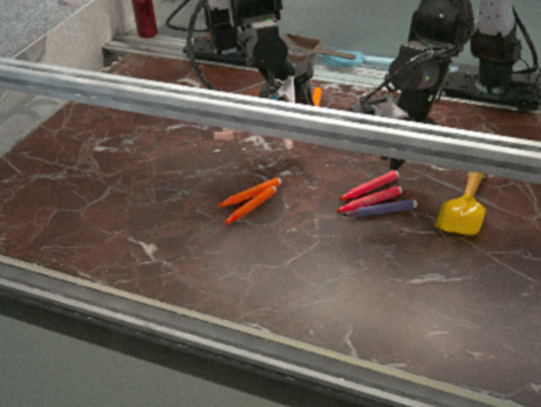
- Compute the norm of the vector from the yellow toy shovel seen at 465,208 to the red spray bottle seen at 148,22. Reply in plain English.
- Straight-line distance, the yellow toy shovel seen at 465,208 to the red spray bottle seen at 148,22: 0.97 meters.
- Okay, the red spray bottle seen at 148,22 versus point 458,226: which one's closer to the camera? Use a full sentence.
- For the red spray bottle seen at 148,22 versus point 458,226, closer to the camera is point 458,226.
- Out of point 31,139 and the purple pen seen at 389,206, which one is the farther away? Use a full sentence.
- When point 31,139 and the purple pen seen at 389,206 are compared by camera distance, the farther is point 31,139.
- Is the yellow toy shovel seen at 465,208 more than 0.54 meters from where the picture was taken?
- yep
